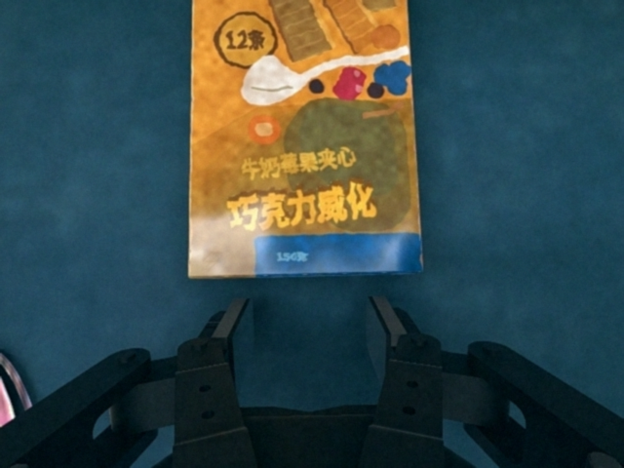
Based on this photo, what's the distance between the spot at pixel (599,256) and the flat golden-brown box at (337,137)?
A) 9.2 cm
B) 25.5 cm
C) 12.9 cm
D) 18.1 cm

C)

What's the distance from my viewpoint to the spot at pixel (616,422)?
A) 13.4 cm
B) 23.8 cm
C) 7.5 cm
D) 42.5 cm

C)

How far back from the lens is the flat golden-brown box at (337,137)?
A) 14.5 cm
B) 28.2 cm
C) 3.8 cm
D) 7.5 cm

A)

